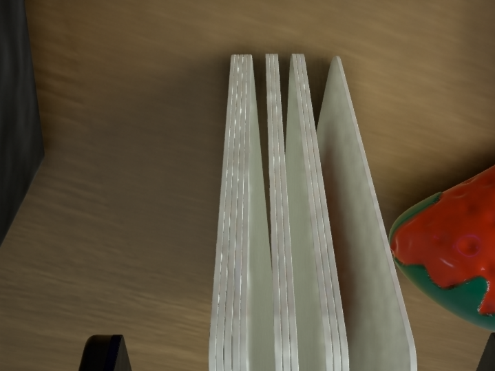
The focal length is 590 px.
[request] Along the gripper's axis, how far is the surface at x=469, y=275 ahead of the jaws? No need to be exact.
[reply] Around 2 cm forward.
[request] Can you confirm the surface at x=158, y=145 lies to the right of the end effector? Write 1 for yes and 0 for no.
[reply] 0
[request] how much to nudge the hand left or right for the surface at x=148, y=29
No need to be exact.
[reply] 4 cm left, approximately.
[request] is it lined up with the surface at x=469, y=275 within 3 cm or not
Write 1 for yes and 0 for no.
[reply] 0
